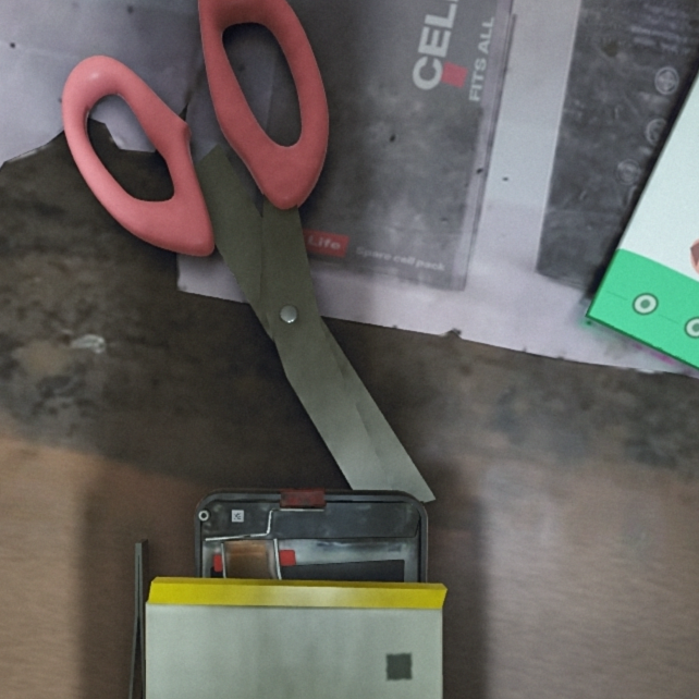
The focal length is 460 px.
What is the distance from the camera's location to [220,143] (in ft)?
0.563

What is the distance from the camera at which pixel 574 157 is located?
0.601 feet

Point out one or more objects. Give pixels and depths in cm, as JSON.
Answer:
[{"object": "pink scissors", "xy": [244, 247], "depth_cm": 16.2}]

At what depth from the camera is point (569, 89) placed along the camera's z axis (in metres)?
0.187

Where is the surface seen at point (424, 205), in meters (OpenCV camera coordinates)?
(0.024, -0.048, 0.175)

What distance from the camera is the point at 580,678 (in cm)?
15.2

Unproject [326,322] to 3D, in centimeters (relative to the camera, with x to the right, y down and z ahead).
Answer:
(-1.0, -0.8, 16.5)

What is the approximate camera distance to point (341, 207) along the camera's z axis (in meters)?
0.172

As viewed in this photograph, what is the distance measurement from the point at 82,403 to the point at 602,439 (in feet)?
0.591

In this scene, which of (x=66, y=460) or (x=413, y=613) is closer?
(x=413, y=613)

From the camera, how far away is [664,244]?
176 mm

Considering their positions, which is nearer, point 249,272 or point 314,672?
point 314,672

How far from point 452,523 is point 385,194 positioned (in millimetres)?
116

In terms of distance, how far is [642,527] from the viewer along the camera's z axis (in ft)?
0.535

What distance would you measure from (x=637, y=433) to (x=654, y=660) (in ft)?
0.252

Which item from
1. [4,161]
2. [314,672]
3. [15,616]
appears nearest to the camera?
[314,672]

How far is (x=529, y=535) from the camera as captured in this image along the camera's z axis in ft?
0.521

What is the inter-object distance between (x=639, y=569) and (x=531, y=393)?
7.0 cm
